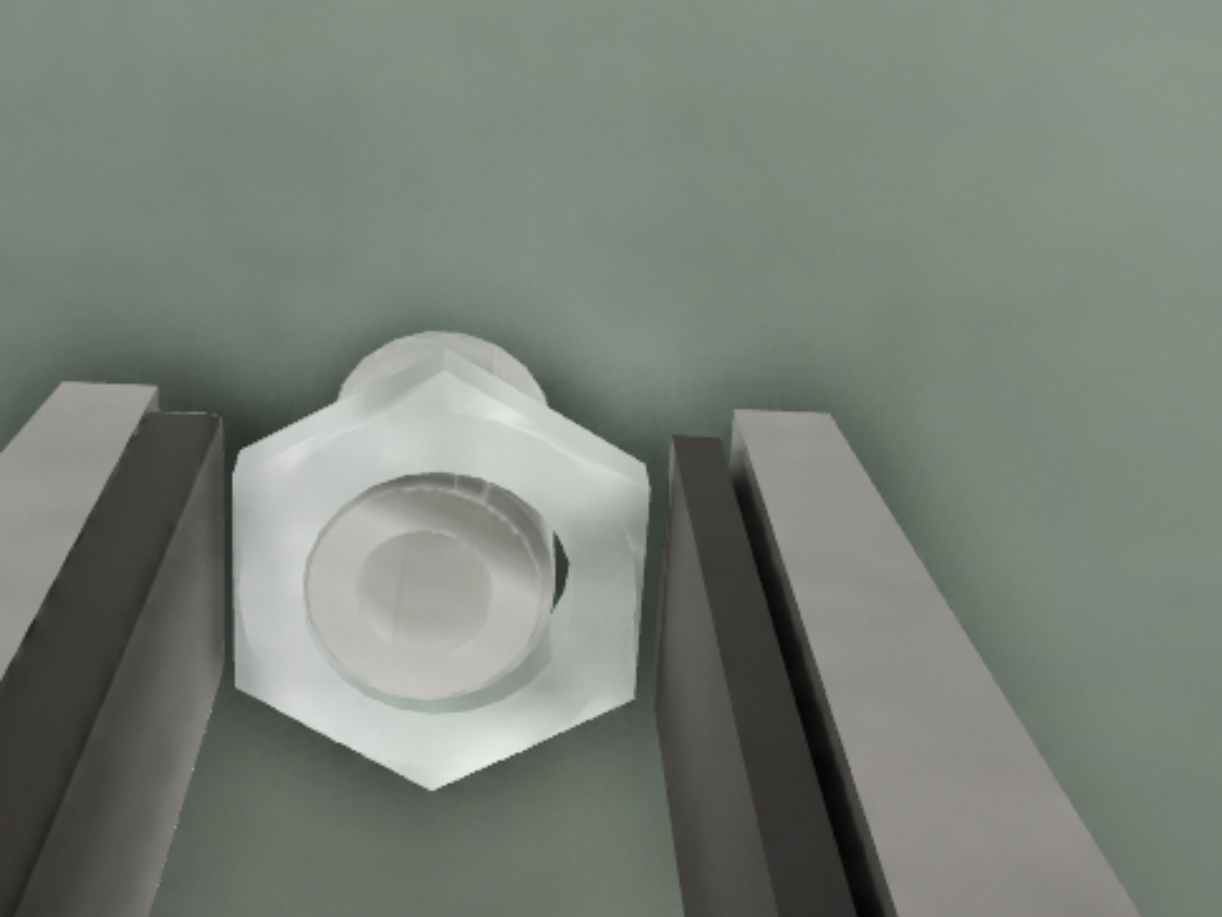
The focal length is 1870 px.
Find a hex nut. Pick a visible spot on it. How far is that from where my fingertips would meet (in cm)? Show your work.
Where the fingertips would meet: pixel (440, 549), depth: about 8.1 cm
Hex nut: pixel (382, 445), depth: about 7.5 cm
Forward = object depth - fingertip depth = 7.5 - 8.1 = -0.6 cm
Right of the fingertips: about -0.2 cm
Down from the fingertips: about -0.5 cm
Straight-line distance = sqrt(forward^2 + right^2 + down^2) = sqrt((-0.6)^2 + (-0.2)^2 + (-0.5)^2) = 0.8 cm
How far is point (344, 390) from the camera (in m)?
0.093
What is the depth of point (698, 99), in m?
0.088
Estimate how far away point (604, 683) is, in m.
0.079
